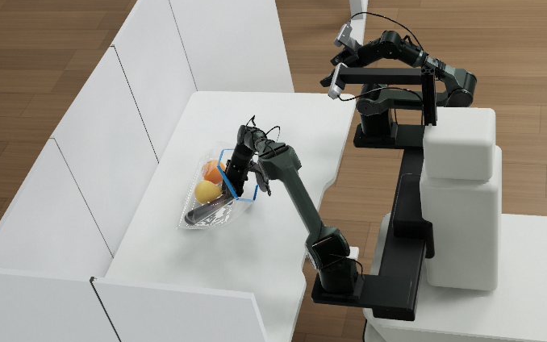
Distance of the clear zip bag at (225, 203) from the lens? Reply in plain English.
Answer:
From the lens, the clear zip bag at (225, 203) is about 2.51 m away.
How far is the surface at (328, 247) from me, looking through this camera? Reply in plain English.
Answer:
From the lens, the surface at (328, 247) is about 2.16 m away.
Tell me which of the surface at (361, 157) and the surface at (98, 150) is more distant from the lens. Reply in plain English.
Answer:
Depth comparison of the surface at (361, 157) and the surface at (98, 150): the farther is the surface at (361, 157).
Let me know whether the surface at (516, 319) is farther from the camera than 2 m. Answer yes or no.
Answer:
yes
